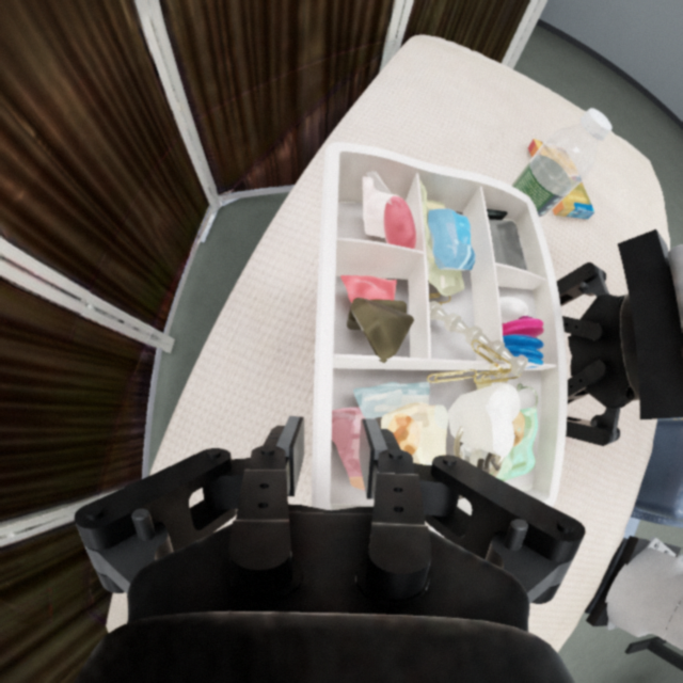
<question>Range to the clear water bottle at <558, 152>? No need to be exact.</question>
<answer>26 cm.</answer>
<question>Range to point <340, 541>? No need to be exact.</question>
<answer>7 cm.</answer>
<question>Range to point <473, 48>? No need to be exact.</question>
<answer>69 cm.</answer>
<question>Range to point <467, 319>? No need to be exact.</question>
<answer>20 cm.</answer>
<question>Range to point <414, 444>? No need to be exact.</question>
<answer>16 cm.</answer>
<question>Range to point <354, 162>? No need to be exact.</question>
<answer>18 cm.</answer>
<question>Which object lies further away from the lens, point <453, 33> or point <408, 125>?</question>
<answer>Point <453, 33>.</answer>
